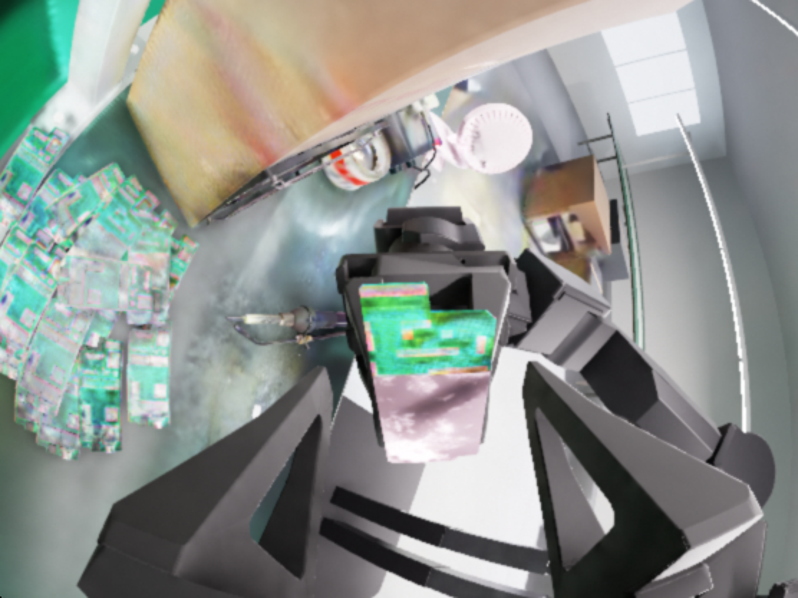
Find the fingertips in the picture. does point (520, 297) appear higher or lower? higher
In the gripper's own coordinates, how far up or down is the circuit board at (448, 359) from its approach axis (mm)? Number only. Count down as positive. -3
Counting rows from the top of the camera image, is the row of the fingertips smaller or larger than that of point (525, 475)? smaller
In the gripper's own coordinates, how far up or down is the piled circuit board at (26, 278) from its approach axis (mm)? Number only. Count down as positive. -6
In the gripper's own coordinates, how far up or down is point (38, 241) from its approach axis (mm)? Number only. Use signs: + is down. -24
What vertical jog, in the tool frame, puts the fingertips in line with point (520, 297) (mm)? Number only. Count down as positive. 126
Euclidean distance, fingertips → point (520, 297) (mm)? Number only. 296
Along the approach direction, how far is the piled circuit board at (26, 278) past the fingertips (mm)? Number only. 58
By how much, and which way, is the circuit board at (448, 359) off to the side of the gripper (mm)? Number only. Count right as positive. 7
